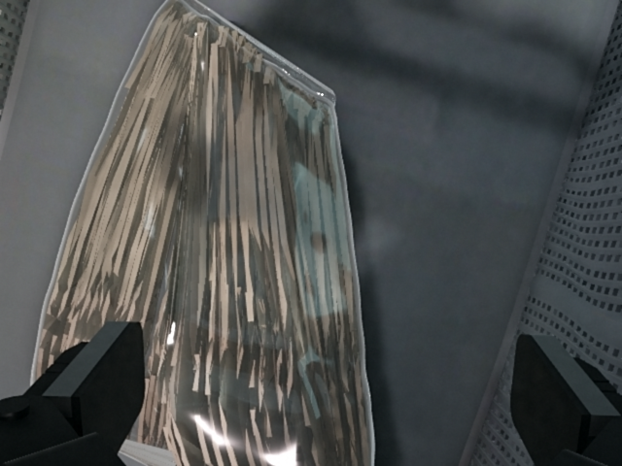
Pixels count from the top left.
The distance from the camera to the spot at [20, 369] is three hundred twelve millimetres.
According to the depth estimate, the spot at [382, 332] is three hundred seven millimetres from the camera.
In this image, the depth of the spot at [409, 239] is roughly three hundred five millimetres.
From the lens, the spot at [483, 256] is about three hundred four millimetres away.
